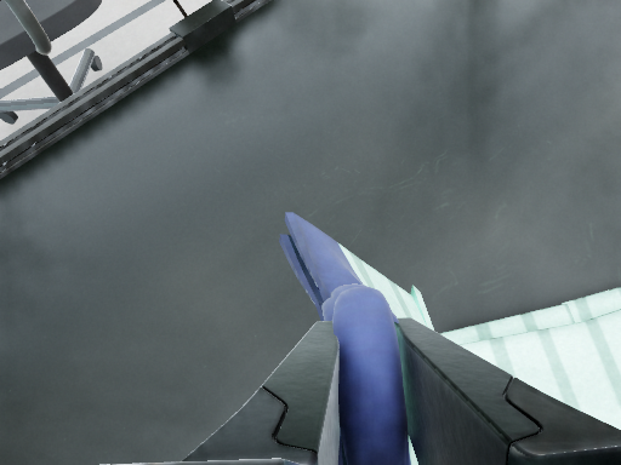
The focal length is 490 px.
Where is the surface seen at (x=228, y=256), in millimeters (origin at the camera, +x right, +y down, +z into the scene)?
(-56, 16, 334)

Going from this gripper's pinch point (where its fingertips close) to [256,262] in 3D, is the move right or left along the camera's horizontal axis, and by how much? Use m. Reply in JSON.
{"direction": "left", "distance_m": 0.048}

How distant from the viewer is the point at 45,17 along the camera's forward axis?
1212mm

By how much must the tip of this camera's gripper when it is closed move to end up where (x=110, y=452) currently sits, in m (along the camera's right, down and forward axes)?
(-0.123, 0.098, 0.164)

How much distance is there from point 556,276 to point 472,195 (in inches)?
2.96

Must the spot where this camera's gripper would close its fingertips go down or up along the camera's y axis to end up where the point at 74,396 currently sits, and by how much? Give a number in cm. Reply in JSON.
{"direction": "down", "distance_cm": 7.4}

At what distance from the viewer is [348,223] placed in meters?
0.335

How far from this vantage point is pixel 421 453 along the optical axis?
0.088 meters

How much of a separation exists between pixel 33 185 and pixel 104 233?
0.299ft

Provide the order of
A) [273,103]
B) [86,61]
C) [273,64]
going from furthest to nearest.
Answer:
[86,61] → [273,64] → [273,103]

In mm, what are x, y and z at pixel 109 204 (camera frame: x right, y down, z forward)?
(-154, -22, 375)

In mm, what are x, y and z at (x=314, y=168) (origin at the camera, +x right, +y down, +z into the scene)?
(3, -48, 366)

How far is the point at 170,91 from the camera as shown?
1.438ft

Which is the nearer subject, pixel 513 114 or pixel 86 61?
pixel 513 114

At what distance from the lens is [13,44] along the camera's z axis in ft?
3.914

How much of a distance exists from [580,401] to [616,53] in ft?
0.947

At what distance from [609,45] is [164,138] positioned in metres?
0.370

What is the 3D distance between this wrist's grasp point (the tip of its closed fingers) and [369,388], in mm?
23

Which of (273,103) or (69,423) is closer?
(69,423)

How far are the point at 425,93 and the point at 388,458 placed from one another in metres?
0.350

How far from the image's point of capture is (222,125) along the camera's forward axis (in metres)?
0.405

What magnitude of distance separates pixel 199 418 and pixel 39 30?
1.189 meters

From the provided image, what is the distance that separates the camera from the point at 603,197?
0.319 meters

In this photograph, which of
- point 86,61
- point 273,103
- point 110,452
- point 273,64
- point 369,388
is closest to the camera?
point 369,388

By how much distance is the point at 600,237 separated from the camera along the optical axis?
30.3cm

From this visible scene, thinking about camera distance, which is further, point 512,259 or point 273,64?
point 273,64

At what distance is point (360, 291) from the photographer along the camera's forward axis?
4.07 inches
